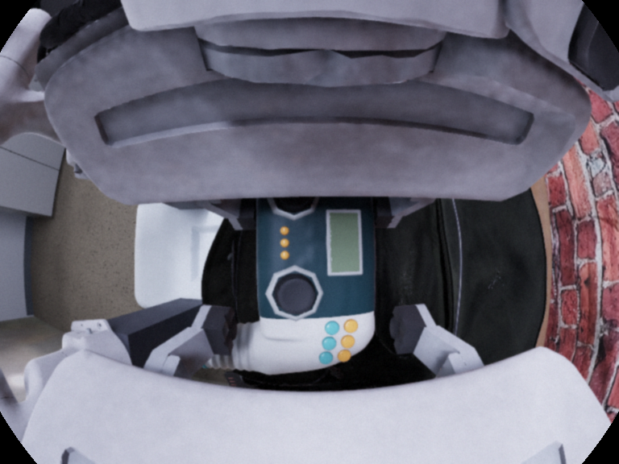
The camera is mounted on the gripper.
Relative to the camera, is the spot at pixel (332, 340) farther off than the spot at pixel (247, 47)?
(A) No (B) Yes
(B) Yes
Relative to the camera, is the spot at pixel (488, 150) farther off than the spot at pixel (480, 288)?
(A) No (B) Yes
(A) No
Relative to the camera, is the spot at pixel (375, 171) farther off than the spot at pixel (421, 367)?
(A) No (B) Yes
(A) No
how far is the spot at pixel (480, 288) from the spot at pixel (375, 171) in real life
(A) 14.1 inches (B) 9.6 inches
(B) 9.6 inches
